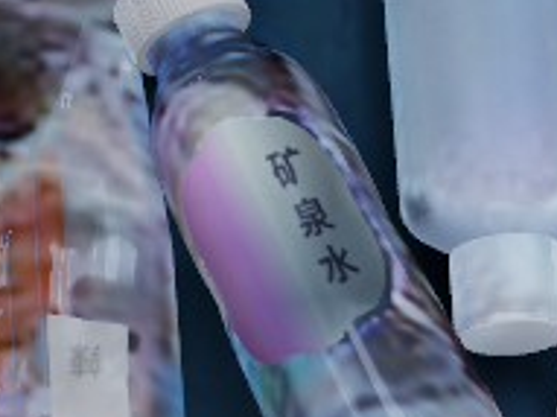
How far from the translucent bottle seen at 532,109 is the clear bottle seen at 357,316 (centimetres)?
The segment joining the clear bottle seen at 357,316 and the translucent bottle seen at 532,109 has a length of 7.4 centimeters.

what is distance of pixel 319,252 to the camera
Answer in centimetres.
The camera's distance to pixel 319,252 comes out to 115.0 centimeters.

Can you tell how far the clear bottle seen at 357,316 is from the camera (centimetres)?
Relative to the camera, the clear bottle seen at 357,316 sits at a depth of 114.3 centimeters.

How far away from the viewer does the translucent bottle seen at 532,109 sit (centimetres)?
The translucent bottle seen at 532,109 is at a depth of 117.2 centimeters.

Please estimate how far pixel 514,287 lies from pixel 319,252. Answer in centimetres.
Pixel 319,252 lies at a distance from pixel 514,287 of about 5.1 centimeters.

